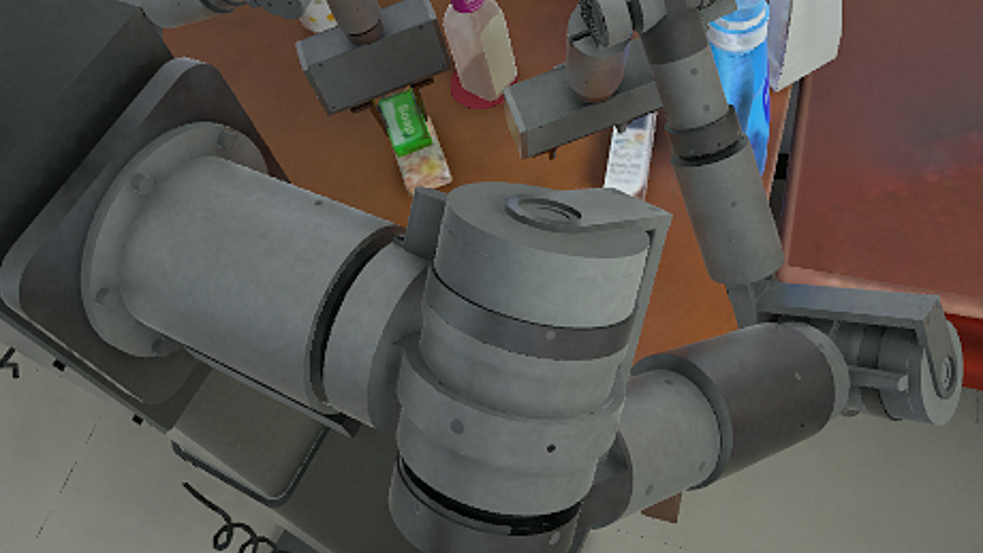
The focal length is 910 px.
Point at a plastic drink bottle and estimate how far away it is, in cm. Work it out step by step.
Pixel: (488, 48)
Endpoints: (451, 50), (508, 32)
Size in the image = √((508 − 451)² + (50 − 32)²) = 60 px
Actual size ≈ 7.4 cm
Depth = focal length × actual size / size in the image = 910 × 7.4 / 60 = 112.2 cm
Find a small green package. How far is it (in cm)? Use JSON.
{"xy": [400, 109], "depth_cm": 109.2}
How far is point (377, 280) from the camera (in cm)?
42.5
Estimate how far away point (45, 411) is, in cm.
190.1
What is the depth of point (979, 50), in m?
1.129
